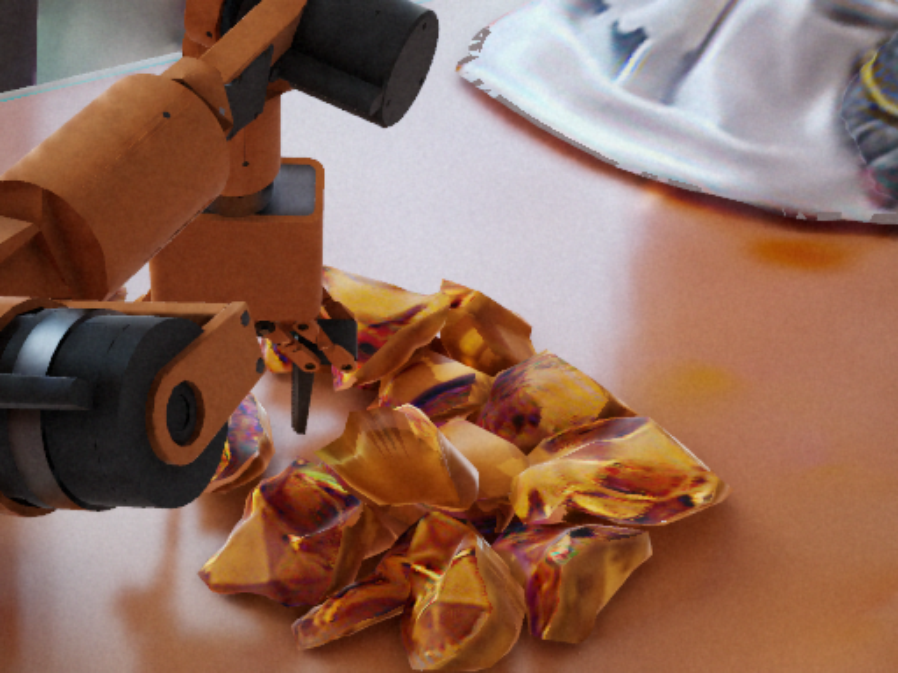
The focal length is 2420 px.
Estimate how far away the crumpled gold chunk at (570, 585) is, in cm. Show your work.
True size ~ 5.9 cm
Edges: (569, 642), (572, 527)
Size in pixels = sqrt((572 - 569)**2 + (642 - 527)**2) = 115 px
Depth = focal length * true size / size in pixels = 2420 * 5.9 / 115 = 124.2 cm
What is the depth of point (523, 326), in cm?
141.2
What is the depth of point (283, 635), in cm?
120.3
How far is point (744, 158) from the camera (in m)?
1.619
